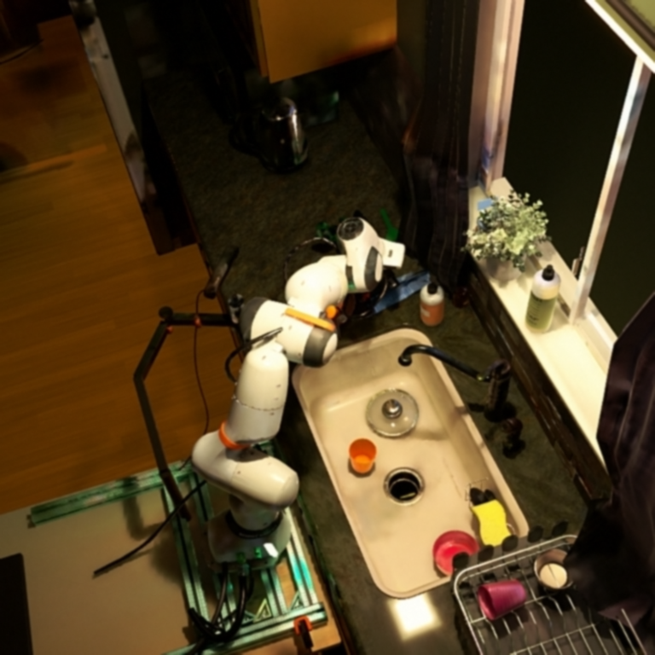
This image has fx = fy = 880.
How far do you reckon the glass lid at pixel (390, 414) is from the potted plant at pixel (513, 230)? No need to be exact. ~0.7 metres.
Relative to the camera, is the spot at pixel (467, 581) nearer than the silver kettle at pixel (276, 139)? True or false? True.
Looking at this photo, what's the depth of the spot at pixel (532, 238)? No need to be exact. ~2.1 metres.
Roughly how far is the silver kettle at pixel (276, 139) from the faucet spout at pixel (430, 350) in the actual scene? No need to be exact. ~1.0 metres.
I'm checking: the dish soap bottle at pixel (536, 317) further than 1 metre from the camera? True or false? True.
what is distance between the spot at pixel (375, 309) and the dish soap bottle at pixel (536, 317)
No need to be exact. ~0.6 metres.
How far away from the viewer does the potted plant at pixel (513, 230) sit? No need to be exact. ~2.1 metres.
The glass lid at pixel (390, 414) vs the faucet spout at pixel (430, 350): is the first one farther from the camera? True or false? True.
